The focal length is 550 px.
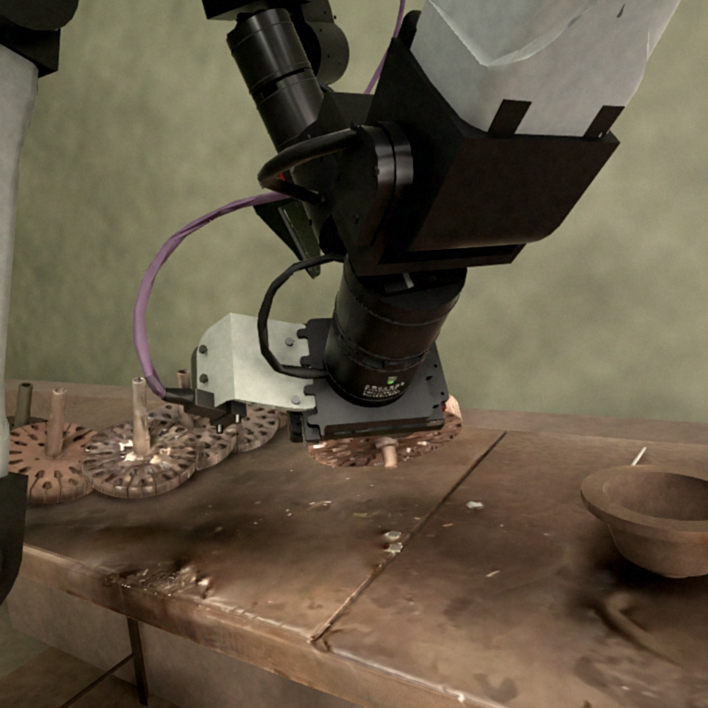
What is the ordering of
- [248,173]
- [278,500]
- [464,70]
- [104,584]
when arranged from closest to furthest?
[464,70] → [104,584] → [278,500] → [248,173]

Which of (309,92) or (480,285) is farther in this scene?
(480,285)

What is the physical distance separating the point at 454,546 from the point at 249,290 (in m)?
0.717

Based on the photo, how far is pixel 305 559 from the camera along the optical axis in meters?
0.449

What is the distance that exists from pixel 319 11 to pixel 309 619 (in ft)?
1.671

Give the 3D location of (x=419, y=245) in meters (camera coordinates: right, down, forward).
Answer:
(0.024, -0.040, 0.203)

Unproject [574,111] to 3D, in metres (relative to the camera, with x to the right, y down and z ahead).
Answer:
(0.069, -0.076, 0.174)

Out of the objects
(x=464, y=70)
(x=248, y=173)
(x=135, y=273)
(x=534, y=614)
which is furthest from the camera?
(x=135, y=273)

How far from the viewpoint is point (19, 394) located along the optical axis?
67.5 centimetres

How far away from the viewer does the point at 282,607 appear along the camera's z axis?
15.24 inches

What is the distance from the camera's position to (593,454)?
0.626m

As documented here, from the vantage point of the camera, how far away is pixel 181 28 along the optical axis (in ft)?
3.359

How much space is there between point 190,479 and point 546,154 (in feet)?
1.873

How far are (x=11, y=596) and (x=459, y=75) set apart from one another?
185.4 centimetres

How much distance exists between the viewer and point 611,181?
0.716 meters

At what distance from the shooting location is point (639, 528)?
1.155ft

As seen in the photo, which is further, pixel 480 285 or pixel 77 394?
pixel 77 394

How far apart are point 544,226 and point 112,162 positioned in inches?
46.47

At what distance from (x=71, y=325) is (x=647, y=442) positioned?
1.258 metres

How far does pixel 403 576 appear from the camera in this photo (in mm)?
413

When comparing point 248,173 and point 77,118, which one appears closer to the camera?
point 248,173

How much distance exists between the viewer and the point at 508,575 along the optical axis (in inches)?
15.89

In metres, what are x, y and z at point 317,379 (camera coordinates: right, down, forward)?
(-0.022, 0.015, 0.336)
